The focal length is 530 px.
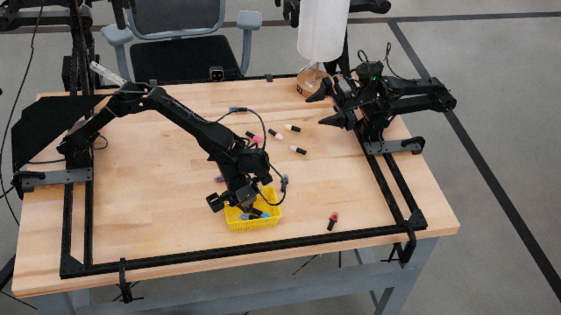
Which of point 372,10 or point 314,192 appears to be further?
point 372,10

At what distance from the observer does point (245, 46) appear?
251.8cm

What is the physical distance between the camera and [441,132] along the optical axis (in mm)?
3116

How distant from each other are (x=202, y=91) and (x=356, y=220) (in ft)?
2.381

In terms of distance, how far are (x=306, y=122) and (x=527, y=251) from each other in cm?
146.4

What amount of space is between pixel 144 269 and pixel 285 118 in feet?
2.356

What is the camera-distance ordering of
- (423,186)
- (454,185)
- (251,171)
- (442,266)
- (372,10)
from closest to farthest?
(251,171) → (423,186) → (372,10) → (442,266) → (454,185)

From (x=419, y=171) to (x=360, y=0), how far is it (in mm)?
799

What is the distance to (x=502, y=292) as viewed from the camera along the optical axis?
2.398m

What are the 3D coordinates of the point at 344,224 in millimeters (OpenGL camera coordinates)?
(184, -192, -1519)

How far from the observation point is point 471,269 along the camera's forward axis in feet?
8.092

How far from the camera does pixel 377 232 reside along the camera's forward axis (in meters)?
1.486

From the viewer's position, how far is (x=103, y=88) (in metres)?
1.825

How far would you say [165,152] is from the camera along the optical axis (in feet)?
5.402

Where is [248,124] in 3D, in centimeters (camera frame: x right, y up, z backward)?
(-10.7, 11.0, -177.1)

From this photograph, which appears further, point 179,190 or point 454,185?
point 454,185

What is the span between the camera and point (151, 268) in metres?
1.362

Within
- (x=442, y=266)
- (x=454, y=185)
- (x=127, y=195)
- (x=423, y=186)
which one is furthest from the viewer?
(x=454, y=185)

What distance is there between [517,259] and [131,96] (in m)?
2.045

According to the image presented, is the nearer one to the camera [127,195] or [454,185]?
[127,195]

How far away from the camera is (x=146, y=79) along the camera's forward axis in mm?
2410

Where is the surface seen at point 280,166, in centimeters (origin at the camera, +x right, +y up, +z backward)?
(-0.1, -2.9, -165.2)

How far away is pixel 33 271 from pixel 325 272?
861 mm
